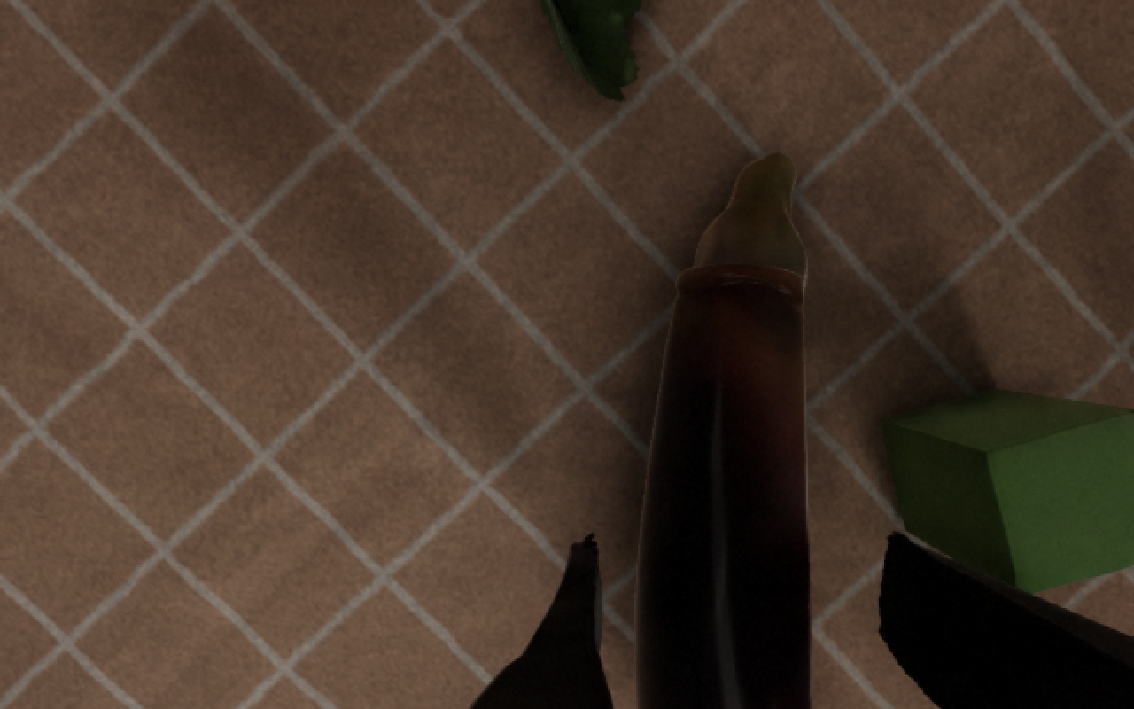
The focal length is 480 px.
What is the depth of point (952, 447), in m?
0.111
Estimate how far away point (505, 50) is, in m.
0.128
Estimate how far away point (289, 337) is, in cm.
13.2
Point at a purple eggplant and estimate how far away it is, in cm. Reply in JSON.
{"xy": [699, 525], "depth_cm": 10.1}
